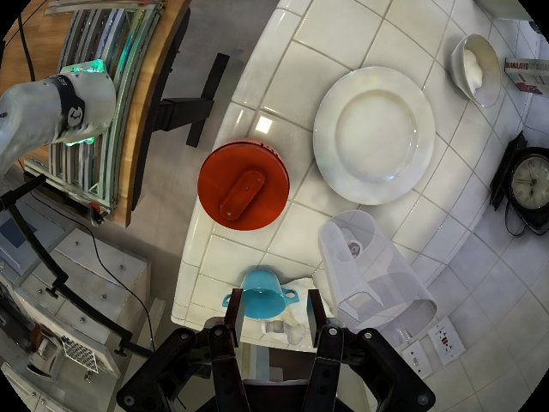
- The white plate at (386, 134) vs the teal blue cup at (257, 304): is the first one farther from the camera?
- no
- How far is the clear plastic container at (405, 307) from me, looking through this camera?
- About 263mm.
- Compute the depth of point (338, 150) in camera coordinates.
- Estimated at 299mm.
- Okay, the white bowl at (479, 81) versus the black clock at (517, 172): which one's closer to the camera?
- The white bowl, it seems.
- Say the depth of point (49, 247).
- It's 1001mm away.
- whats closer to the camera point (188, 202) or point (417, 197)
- The nearer one is point (417, 197).
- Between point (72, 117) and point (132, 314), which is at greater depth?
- It's point (132, 314).
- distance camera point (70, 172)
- About 387mm from the camera.
